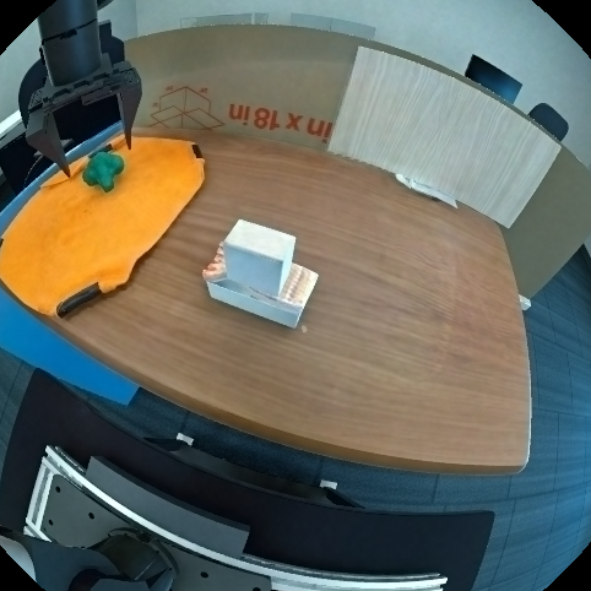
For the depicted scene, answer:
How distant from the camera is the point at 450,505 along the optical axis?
0.699m

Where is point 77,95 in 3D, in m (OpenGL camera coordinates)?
(-0.191, 0.179, -0.126)

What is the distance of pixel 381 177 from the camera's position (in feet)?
1.019

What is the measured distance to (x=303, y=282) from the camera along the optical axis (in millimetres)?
172

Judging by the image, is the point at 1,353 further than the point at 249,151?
Yes

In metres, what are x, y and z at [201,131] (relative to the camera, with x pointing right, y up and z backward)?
(-0.142, 0.250, -0.331)

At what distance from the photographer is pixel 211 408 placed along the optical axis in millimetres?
151

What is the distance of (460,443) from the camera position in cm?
15.1

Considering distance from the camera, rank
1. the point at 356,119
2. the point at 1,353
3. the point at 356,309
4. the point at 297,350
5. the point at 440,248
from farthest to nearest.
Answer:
1. the point at 1,353
2. the point at 356,119
3. the point at 440,248
4. the point at 356,309
5. the point at 297,350

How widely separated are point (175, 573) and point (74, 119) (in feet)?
4.113

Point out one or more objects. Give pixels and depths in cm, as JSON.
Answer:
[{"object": "white block", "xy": [270, 248], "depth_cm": 13.9}, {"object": "green broccoli", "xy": [102, 173], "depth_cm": 22.5}, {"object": "orange cloth", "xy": [66, 249], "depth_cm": 19.4}]

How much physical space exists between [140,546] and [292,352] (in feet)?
0.613

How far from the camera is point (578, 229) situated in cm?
25.0

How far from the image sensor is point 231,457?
2.495 ft

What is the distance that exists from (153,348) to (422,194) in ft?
1.145

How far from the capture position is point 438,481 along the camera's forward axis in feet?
2.493

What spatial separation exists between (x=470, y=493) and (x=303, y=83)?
141.4 centimetres

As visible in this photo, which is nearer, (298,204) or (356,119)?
(298,204)
